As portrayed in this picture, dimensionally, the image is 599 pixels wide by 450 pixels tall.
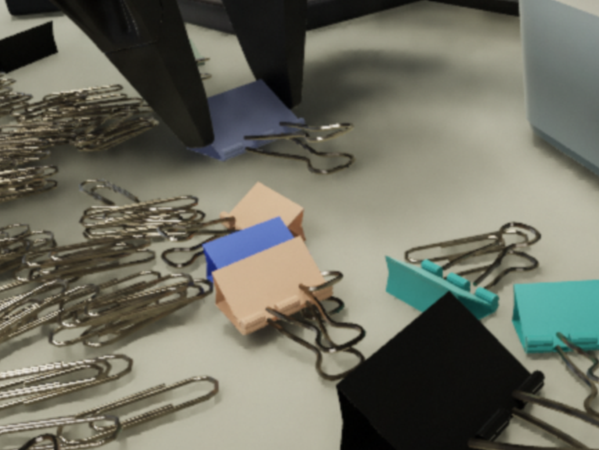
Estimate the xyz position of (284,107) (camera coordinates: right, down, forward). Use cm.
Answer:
(-0.5, -3.6, 27.6)

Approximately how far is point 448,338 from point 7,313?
0.290ft

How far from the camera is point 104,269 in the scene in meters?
0.20

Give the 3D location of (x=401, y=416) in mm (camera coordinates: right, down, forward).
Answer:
(15, 29, 136)

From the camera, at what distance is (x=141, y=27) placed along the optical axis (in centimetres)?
23.4

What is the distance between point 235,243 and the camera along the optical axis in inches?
7.62

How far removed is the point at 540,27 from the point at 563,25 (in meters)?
0.01

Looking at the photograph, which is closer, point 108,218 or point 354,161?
point 108,218

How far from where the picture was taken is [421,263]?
0.19 metres

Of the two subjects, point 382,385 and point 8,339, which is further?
point 8,339

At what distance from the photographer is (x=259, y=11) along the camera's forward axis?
0.27m

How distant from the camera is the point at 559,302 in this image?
0.544 feet

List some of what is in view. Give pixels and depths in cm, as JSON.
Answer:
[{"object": "teal binder clip", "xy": [595, 316], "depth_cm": 16.4}, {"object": "black binder clip", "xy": [437, 374], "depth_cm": 14.4}, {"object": "peach binder clip", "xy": [260, 202], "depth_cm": 21.4}, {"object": "large light blue binder clip", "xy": [249, 129], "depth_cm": 26.6}]

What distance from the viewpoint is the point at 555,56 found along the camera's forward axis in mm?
226

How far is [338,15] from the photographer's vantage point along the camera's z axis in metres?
0.39

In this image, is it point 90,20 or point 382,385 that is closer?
point 382,385

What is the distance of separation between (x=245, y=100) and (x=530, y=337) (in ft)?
0.45

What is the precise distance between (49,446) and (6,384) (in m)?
0.02
